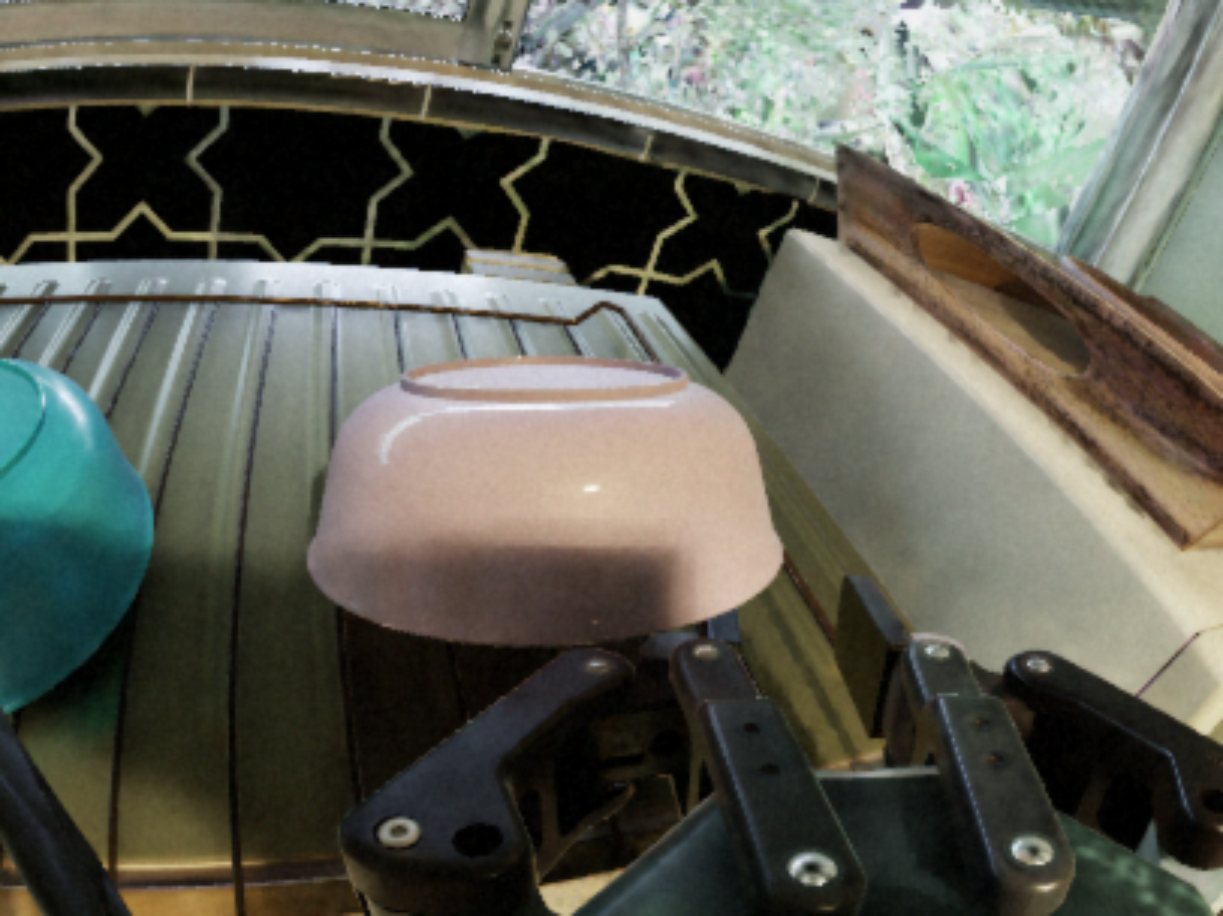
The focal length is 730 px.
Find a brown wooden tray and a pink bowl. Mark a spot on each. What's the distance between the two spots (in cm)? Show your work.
Brown wooden tray: pixel (965, 266), depth ≈ 52.1 cm
Pink bowl: pixel (579, 507), depth ≈ 12.6 cm
Offset in the image plane ≈ 33.2 cm
Depth offset = 52.1 - 12.6 = 39.5 cm
Straight-line distance = √(offset in the image plane² + depth offset²) = √(33.2² + 39.5²) = 51.6 cm
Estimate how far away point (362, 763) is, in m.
0.15
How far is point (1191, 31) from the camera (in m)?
0.61
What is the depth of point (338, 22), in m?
0.38
